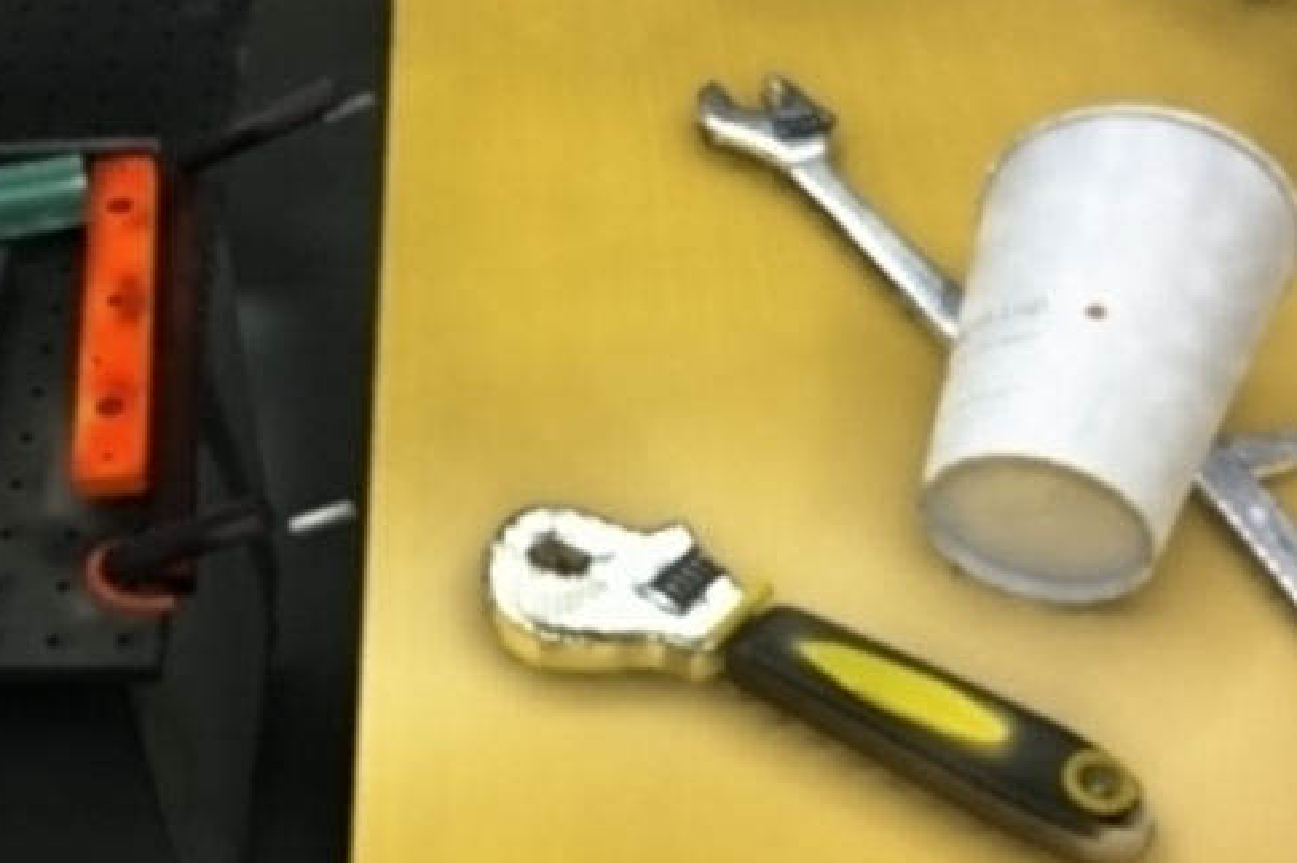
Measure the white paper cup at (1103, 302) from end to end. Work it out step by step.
Physical span ≈ 12.8 cm
Endpoints: (969, 573), (1195, 118)
Span in pixels = √((1195 - 969)² + (573 - 118)²) = 508 px
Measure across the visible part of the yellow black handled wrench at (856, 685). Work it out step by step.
Physical span ≈ 16.6 cm
Endpoints: (485, 546), (1146, 794)
Span in pixels = √((1146 - 485)² + (794 - 546)²) = 706 px
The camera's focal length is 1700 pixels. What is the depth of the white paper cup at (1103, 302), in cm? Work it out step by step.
Distance = focal length · physical span / span in pixels = 1700 · 12.8 / 508 = 42.8 cm
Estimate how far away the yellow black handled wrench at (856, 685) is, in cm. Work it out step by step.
Distance = focal length · physical span / span in pixels = 1700 · 16.6 / 706 = 40.0 cm
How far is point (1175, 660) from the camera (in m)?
0.429
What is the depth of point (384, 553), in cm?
45.4
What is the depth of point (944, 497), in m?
0.431
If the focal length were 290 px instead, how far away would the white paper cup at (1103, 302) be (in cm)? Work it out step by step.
Distance = focal length · physical span / span in pixels = 290 · 12.8 / 508 = 7.3 cm
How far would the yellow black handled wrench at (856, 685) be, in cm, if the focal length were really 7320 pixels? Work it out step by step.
Distance = focal length · physical span / span in pixels = 7320 · 16.6 / 706 = 172.1 cm
